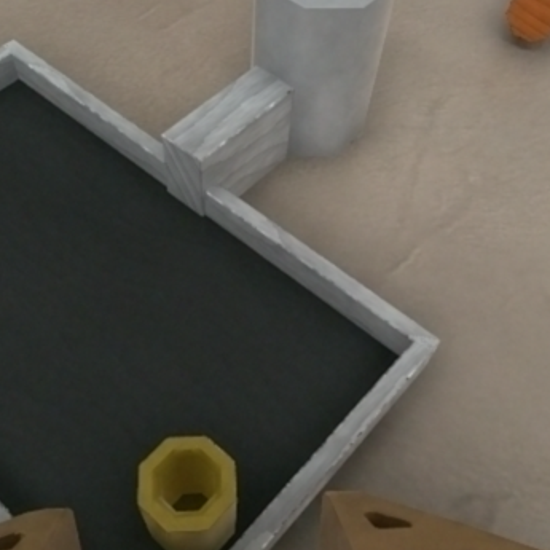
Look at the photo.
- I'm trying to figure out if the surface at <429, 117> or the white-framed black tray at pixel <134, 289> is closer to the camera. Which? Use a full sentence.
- The surface at <429, 117> and the white-framed black tray at pixel <134, 289> differ in depth, and the closer of them is the white-framed black tray at pixel <134, 289>.
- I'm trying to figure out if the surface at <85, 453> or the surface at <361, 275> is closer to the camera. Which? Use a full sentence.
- The surface at <85, 453> and the surface at <361, 275> differ in depth, and the closer of them is the surface at <85, 453>.
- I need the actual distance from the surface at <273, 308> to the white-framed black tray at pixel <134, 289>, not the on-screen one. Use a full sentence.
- The actual distance between the surface at <273, 308> and the white-framed black tray at pixel <134, 289> is close to 3.1 cm.
